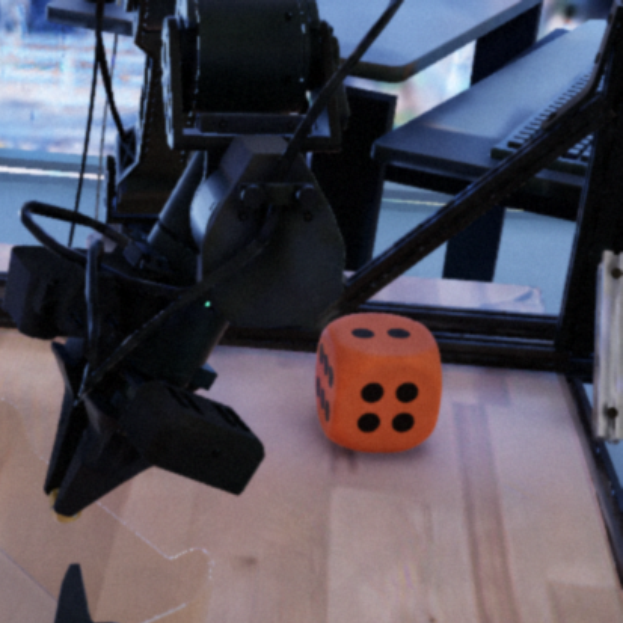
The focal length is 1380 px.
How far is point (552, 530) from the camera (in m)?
0.942
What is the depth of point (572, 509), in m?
0.966
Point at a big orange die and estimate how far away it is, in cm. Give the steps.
Position in the image: (355, 405)
Opposite edges: (378, 313), (378, 452)
Apparent span = 452 - 313 = 139 px
Real span: about 10.7 cm
Depth = focal length * real span / apparent span = 1380 * 10.7 / 139 = 106.2 cm
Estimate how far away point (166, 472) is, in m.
0.993
